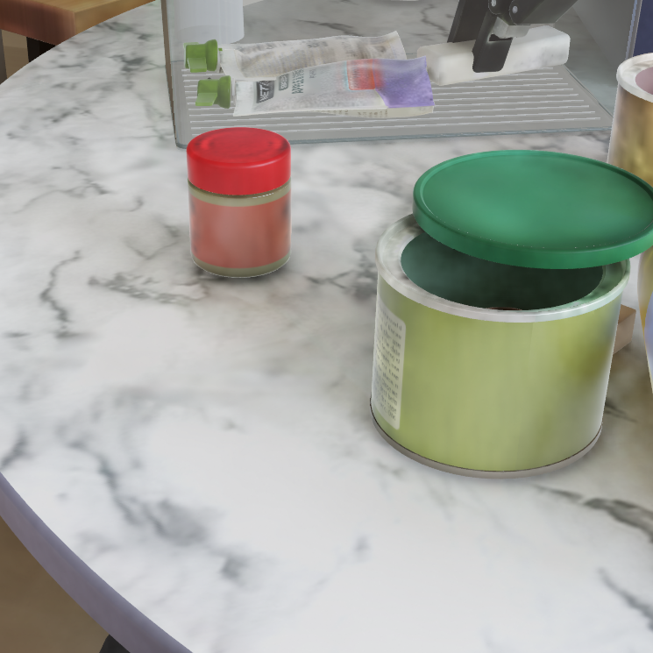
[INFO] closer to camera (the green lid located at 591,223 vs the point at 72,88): green lid located at 591,223
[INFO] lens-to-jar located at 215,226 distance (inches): 20.7
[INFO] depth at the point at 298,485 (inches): 16.3
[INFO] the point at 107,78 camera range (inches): 30.1
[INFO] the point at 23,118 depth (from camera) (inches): 27.7
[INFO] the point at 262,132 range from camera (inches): 21.3
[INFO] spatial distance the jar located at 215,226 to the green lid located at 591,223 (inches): 6.6
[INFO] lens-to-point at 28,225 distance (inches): 22.9
